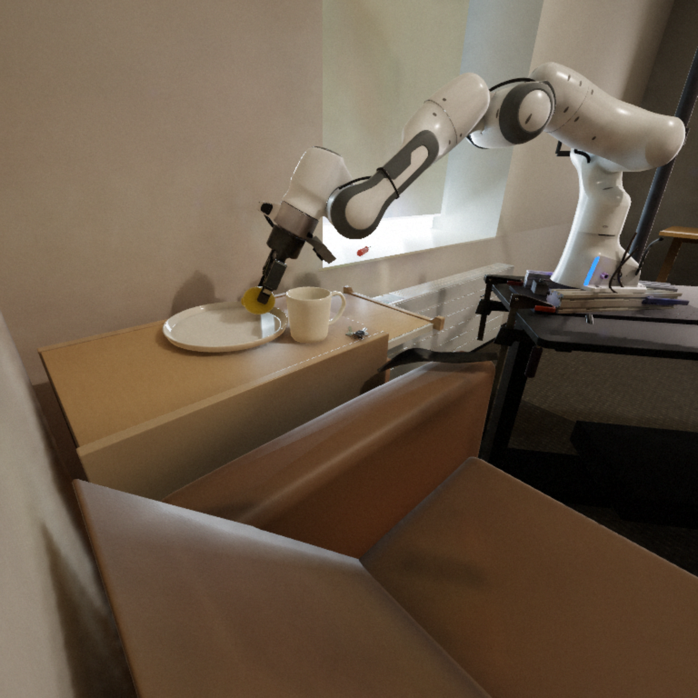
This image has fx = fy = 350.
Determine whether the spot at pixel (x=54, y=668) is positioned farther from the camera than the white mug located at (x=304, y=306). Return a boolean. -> false
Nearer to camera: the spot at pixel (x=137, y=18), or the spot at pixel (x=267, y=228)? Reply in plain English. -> Of the spot at pixel (x=137, y=18) and the spot at pixel (x=267, y=228), the one in front from the camera's view is the spot at pixel (x=137, y=18).
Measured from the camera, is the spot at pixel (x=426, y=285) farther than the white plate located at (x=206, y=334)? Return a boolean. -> true
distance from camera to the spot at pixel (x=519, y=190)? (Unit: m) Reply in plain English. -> The picture puts the spot at pixel (x=519, y=190) at a depth of 2.069 meters.
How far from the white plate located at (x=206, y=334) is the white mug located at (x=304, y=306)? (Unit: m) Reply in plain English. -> The Euclidean distance from the white mug located at (x=304, y=306) to the white plate located at (x=206, y=334) measures 0.222 meters.
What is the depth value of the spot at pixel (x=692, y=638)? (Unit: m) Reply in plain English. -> In camera coordinates, the spot at pixel (x=692, y=638) has a depth of 0.513 meters.
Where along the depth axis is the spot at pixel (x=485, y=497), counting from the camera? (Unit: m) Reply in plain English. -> The camera depth at the spot at pixel (x=485, y=497) is 0.734 meters.
